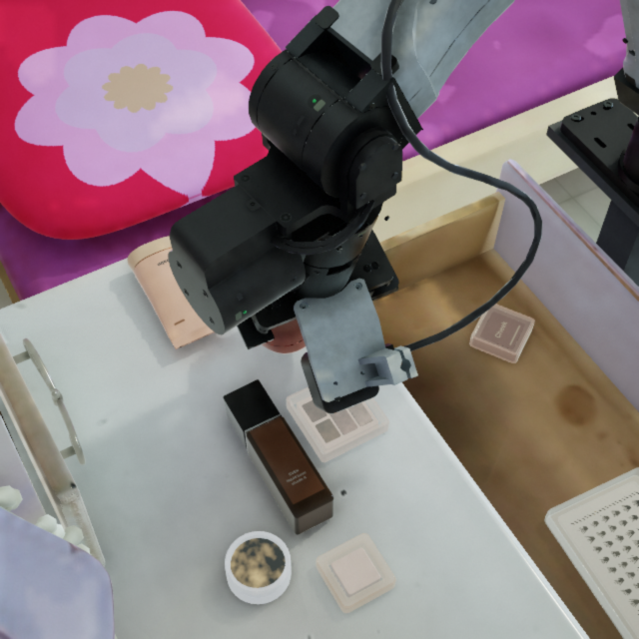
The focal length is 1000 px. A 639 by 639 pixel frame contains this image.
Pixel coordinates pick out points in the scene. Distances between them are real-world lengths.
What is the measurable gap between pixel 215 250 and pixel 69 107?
0.699 metres

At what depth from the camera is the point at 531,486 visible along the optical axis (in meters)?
0.906

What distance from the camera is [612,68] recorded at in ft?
4.585

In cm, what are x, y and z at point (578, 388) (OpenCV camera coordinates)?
(25.0, 6.7, 96.9)

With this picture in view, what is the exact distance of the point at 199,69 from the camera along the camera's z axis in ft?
3.959

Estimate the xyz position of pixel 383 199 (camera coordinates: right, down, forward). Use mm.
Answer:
(36, -67, 561)

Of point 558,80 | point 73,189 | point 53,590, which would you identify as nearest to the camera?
point 53,590

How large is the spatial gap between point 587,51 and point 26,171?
0.773 m

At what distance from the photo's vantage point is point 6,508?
0.516 meters

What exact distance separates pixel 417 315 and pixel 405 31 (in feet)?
1.744

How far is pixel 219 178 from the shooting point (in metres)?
1.150

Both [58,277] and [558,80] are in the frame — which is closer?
[58,277]

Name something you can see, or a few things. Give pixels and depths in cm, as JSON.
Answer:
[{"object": "dark brown foundation bottle", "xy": [293, 491], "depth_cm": 70.2}, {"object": "small white round jar", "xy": [260, 598], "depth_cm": 67.7}, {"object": "small translucent square compact", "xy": [357, 568], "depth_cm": 69.1}, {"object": "pink blush compact", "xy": [498, 321], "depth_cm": 99.8}]

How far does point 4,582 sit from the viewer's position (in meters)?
0.499

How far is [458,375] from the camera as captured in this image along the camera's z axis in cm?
97.7

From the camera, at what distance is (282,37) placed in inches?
55.05

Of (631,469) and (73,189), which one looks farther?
(73,189)

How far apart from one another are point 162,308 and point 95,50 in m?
0.540
